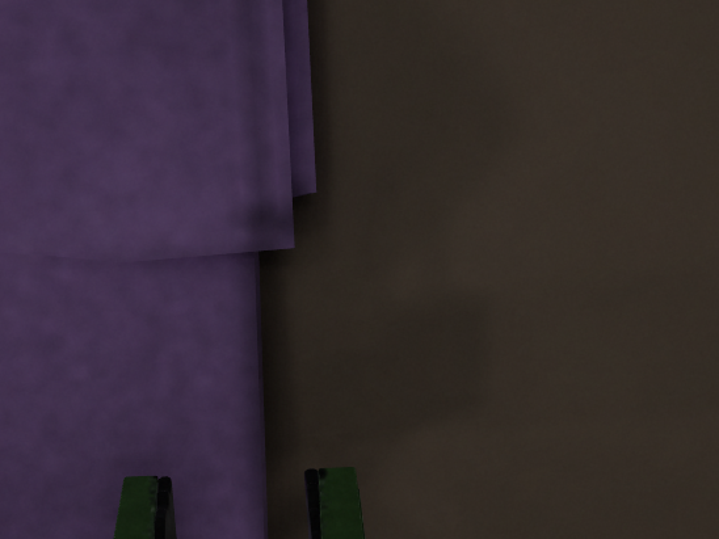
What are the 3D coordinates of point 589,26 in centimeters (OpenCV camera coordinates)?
(4.3, -4.6, 17.0)

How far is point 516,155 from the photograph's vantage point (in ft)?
0.58

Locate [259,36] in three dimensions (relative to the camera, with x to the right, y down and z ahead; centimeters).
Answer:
(-1.7, -4.0, 15.0)

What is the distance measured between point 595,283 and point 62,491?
0.12 metres

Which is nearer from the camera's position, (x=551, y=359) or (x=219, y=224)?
(x=219, y=224)

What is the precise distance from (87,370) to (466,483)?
3.55 inches

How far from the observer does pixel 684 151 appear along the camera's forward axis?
0.604 feet

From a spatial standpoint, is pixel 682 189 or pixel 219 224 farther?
pixel 682 189

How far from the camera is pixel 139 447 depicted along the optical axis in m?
0.17

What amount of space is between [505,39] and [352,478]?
0.279 feet

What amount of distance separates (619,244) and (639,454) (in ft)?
0.18

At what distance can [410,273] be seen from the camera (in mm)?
183

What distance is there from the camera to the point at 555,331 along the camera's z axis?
0.20 m

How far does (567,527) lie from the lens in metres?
0.22

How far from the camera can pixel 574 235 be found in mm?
187

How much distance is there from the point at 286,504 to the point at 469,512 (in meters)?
0.04

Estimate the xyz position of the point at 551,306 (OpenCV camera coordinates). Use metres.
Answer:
(0.041, 0.008, 0.192)

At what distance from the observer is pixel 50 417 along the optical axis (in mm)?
168

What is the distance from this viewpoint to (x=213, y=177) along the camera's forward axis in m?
0.16

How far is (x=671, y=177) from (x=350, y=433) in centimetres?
8.6

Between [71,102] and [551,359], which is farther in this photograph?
[551,359]
